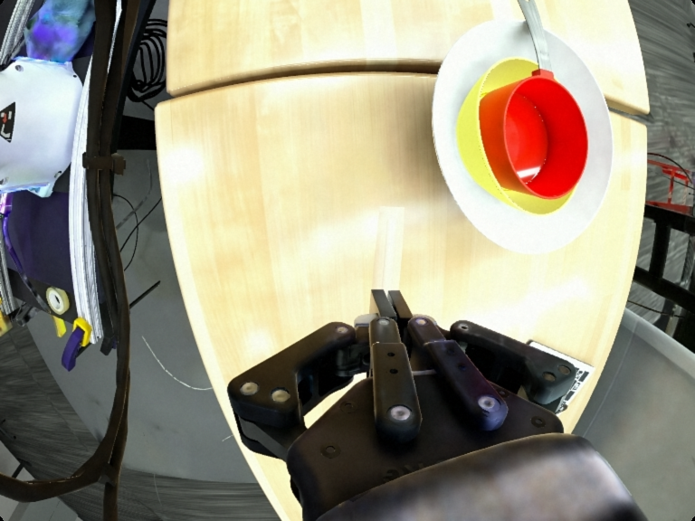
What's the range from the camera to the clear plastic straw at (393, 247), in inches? Looks like 6.3 inches.
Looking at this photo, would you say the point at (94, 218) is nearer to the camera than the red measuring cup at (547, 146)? yes
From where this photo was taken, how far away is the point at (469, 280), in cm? Looks like 27.7 centimetres.
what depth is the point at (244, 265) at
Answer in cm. Depth: 25.4 centimetres.
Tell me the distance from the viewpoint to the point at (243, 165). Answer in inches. Roughly 9.0 inches.
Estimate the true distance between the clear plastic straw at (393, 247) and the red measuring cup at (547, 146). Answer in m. 0.180 metres or so.
